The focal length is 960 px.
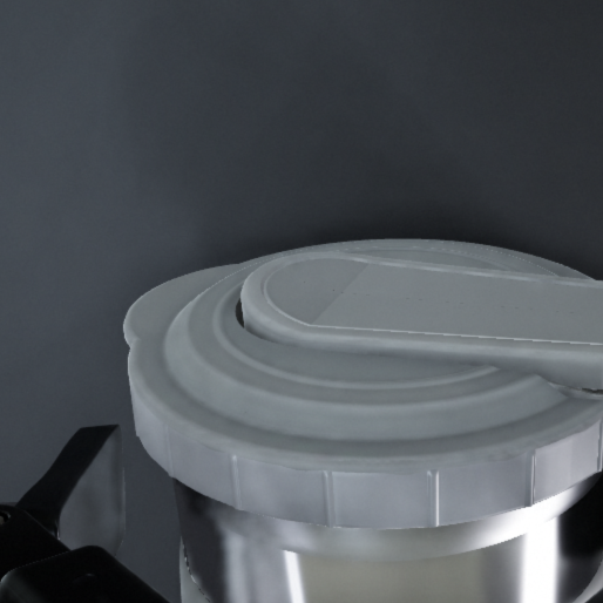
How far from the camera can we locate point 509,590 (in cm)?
14.4

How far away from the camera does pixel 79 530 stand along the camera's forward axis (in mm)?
144

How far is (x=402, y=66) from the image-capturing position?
19.1 centimetres

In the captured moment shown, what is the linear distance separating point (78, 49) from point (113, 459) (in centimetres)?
8.3

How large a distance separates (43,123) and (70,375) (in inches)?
2.33

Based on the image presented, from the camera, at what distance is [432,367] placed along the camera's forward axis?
14.3 cm

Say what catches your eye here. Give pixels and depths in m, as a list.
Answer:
- grey flask lid [333,401]: 0.136 m

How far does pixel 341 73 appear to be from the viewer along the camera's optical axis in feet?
0.629

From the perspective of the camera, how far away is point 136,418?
156 millimetres

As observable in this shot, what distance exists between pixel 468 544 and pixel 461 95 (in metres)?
0.094

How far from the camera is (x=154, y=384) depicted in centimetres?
15.1

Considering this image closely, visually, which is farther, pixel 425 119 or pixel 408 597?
pixel 425 119

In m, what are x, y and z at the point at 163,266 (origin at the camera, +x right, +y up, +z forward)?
(-0.030, 0.008, 0.212)

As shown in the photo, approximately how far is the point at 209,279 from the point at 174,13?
5.2 centimetres

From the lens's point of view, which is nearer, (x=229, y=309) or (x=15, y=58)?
(x=229, y=309)

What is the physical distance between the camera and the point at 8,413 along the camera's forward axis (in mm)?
230

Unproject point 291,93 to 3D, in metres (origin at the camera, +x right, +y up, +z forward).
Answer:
(-0.002, 0.042, 0.194)

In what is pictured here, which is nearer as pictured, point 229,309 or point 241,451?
point 241,451
